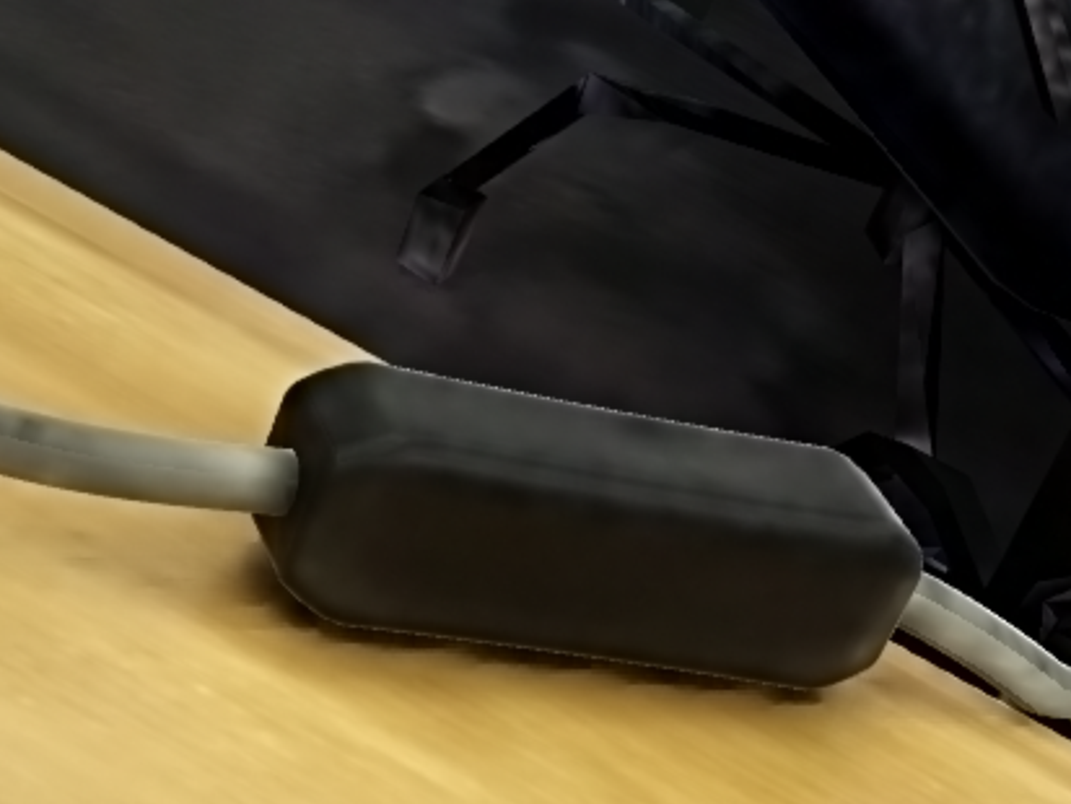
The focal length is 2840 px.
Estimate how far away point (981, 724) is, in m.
0.286
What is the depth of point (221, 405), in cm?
28.0
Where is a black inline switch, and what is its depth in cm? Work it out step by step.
Pixel: (610, 532)
Opposite edges: (566, 653), (612, 410)
Size in pixels = √((612 - 566)² + (653 - 410)²) = 247 px
Physical size ≈ 2.3 cm
Depth = focal length × physical size / size in pixels = 2840 × 2.3 / 247 = 26.4 cm
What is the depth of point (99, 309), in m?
0.287
